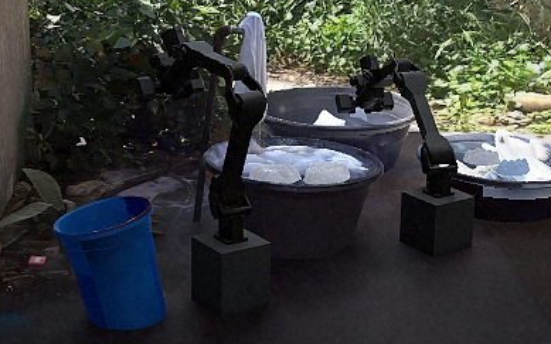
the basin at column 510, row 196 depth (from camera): 11.1 feet
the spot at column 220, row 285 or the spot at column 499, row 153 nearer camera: the spot at column 220, row 285
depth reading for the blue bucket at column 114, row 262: 8.9 feet
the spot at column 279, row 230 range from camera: 10.3 feet
